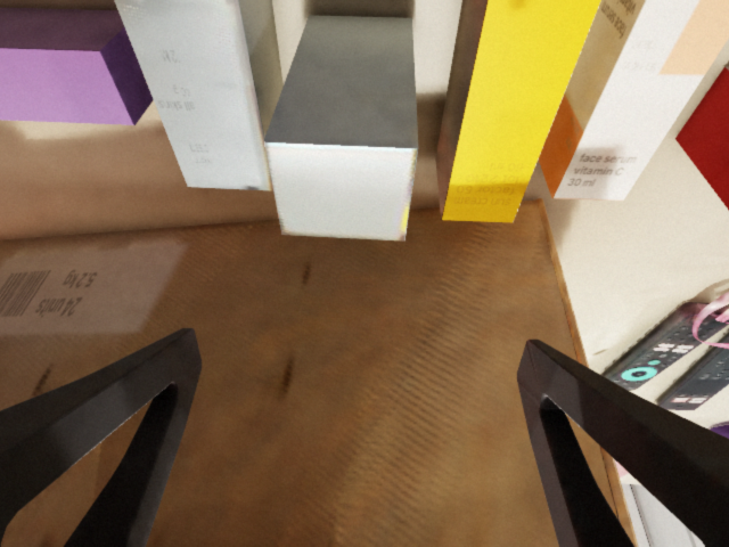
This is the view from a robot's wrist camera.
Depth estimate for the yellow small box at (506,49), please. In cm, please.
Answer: It's about 16.4 cm away.
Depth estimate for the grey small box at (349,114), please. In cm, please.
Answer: It's about 15.1 cm away.
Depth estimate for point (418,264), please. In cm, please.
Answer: It's about 27.2 cm away.
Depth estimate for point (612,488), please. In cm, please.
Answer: It's about 17.8 cm away.
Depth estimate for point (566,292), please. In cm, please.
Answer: It's about 24.2 cm away.
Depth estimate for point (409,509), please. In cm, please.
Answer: It's about 18.1 cm away.
